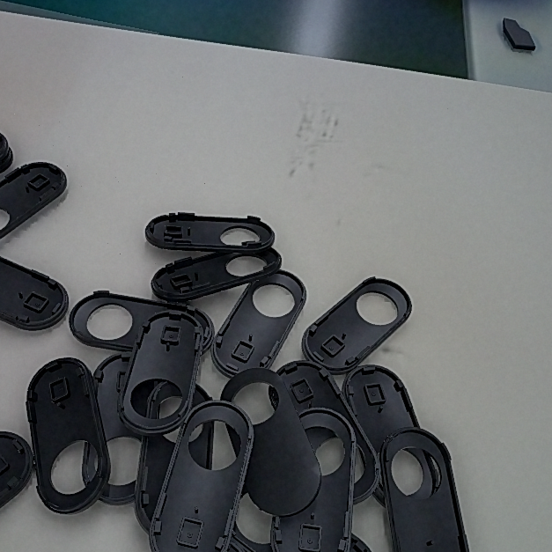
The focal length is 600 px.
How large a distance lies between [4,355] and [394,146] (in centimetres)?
12.6

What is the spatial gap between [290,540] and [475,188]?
0.384 ft

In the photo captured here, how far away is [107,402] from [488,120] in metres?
0.152

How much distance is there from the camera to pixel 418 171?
0.593ft

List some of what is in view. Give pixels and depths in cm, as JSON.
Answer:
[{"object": "black shell", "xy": [314, 549], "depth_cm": 10.4}]

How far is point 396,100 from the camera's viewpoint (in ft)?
0.664

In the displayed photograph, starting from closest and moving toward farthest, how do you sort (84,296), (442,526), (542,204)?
(442,526)
(84,296)
(542,204)

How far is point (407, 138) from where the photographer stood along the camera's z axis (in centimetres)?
19.0

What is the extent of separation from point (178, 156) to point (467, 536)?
0.122 m

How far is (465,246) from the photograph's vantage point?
163 millimetres

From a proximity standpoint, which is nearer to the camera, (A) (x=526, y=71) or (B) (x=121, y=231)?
(B) (x=121, y=231)

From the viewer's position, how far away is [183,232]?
152 millimetres

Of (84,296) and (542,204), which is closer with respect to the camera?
(84,296)

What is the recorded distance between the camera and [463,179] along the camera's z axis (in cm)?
18.1

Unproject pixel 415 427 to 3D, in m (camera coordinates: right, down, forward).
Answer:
(0.028, 0.030, 0.121)

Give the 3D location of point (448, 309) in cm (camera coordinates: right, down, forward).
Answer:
(4.2, 0.8, 14.9)

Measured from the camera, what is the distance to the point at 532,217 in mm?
173

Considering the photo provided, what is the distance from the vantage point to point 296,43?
0.219 m
